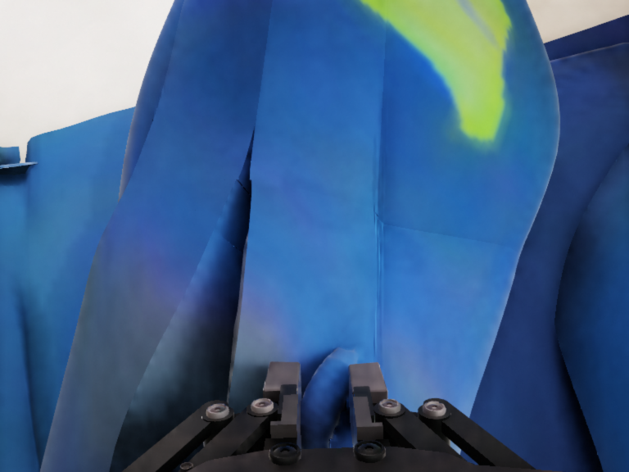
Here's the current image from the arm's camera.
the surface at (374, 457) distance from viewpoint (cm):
11
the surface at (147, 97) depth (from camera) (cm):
26
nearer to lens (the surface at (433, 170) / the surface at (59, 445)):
surface at (59, 445)
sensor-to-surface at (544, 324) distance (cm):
29
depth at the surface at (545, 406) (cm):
27
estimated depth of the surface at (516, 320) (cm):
29
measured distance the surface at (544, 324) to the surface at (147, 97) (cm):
21
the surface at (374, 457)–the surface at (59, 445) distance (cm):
11
